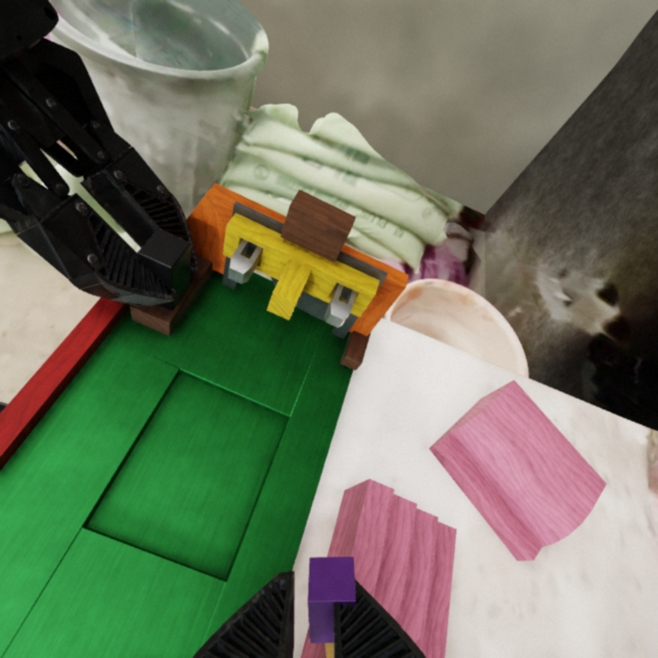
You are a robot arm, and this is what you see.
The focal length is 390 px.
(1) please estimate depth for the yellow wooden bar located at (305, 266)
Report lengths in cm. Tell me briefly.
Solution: Around 22.4 centimeters.
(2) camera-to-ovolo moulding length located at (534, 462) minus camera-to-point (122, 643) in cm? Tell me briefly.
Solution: 8.8 centimeters farther.
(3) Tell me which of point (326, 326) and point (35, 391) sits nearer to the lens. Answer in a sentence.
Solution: That would be point (35, 391).
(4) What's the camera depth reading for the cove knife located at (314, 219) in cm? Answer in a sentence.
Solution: It's roughly 20.5 centimeters from the lens.
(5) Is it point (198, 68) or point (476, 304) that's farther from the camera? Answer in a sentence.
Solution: That's point (198, 68).
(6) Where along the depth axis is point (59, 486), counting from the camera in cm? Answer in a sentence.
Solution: It's about 19.5 centimeters away.
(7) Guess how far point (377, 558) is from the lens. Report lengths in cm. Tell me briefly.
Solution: Maybe 19.9 centimeters.
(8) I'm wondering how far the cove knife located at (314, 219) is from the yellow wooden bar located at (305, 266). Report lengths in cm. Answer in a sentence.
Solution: My estimate is 2.9 centimeters.
